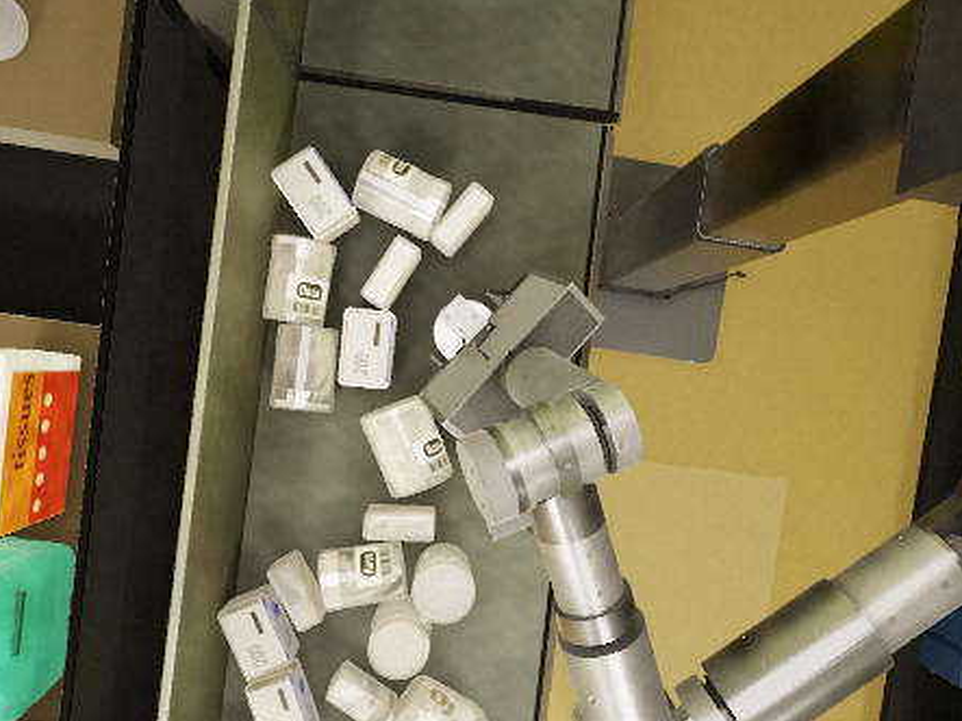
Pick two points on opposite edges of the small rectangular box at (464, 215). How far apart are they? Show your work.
Actual size ~ 7.5 cm
Opposite edges: (438, 247), (486, 190)
Size in the image = sqrt((486 - 438)**2 + (247 - 190)**2) = 75 px
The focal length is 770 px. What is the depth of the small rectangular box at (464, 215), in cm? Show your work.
Distance from the camera = focal length * actual size / size in the image = 770 * 7.5 / 75 = 77.0 cm
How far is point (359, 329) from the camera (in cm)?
77.4
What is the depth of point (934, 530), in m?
0.61
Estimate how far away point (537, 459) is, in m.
0.45
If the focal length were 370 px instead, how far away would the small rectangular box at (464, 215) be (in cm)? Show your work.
Distance from the camera = focal length * actual size / size in the image = 370 * 7.5 / 75 = 37.0 cm
